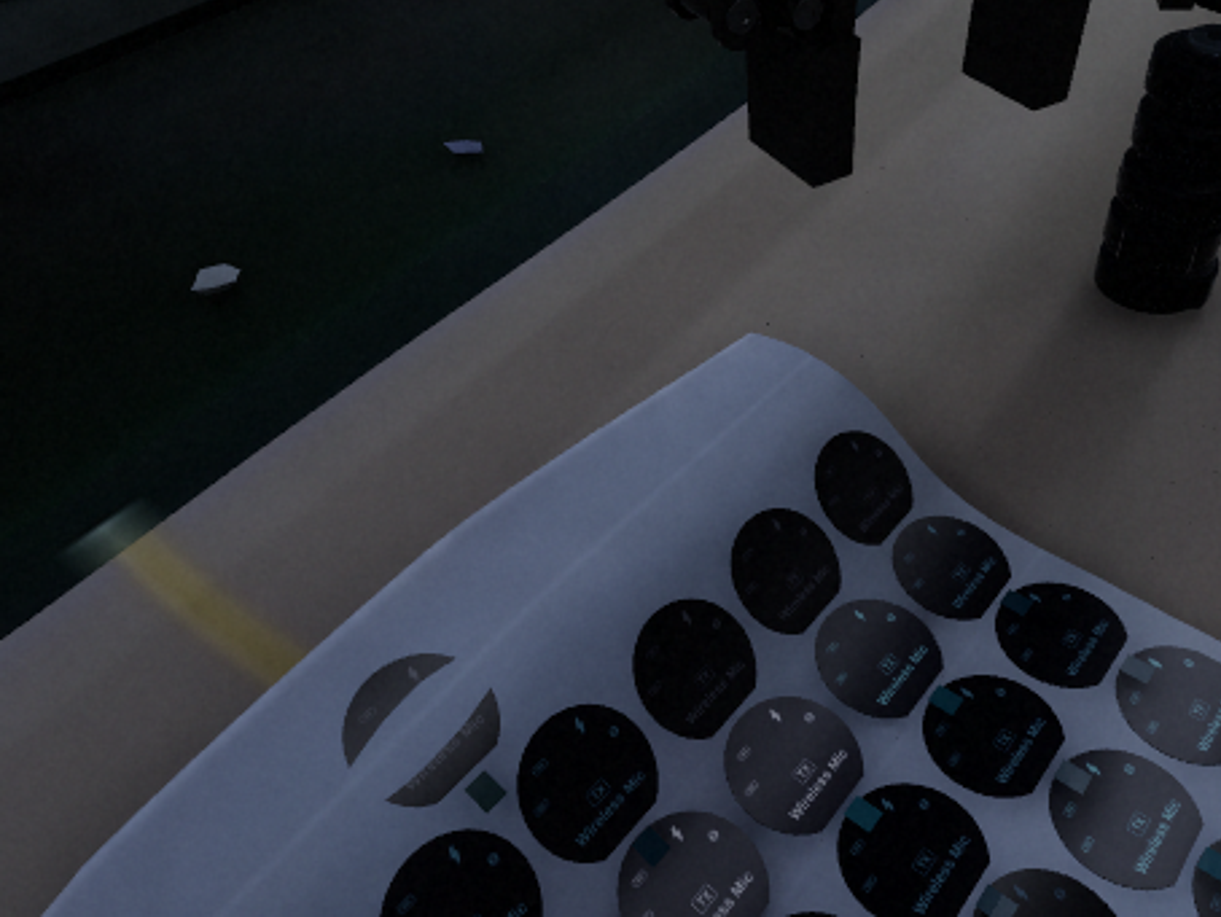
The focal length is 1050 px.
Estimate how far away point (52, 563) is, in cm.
23.9
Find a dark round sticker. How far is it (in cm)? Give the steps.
Pixel: (442, 781)
Edge pixels: (441, 747), (497, 801)
Apparent size = sqrt((497 - 441)^2 + (801 - 747)^2) = 78 px
True size: about 1.3 cm
Distance = focal length * true size / apparent size = 1050 * 1.3 / 78 = 17.5 cm
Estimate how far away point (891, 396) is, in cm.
26.6
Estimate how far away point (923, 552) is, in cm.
22.0
